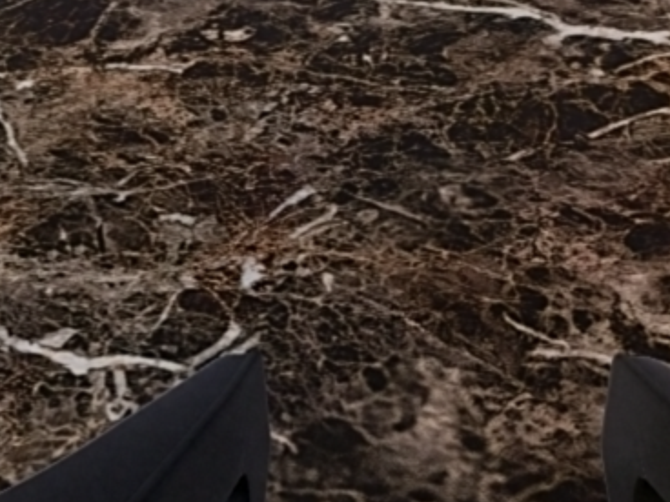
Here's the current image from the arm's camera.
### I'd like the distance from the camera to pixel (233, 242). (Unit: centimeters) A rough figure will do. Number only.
35

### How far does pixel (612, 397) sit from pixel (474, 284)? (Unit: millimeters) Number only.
227

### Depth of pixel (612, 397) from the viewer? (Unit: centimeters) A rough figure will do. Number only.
10

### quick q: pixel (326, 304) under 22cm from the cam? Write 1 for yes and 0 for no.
0

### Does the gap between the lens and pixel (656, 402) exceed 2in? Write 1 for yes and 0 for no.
1

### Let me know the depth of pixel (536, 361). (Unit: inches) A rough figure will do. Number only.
12

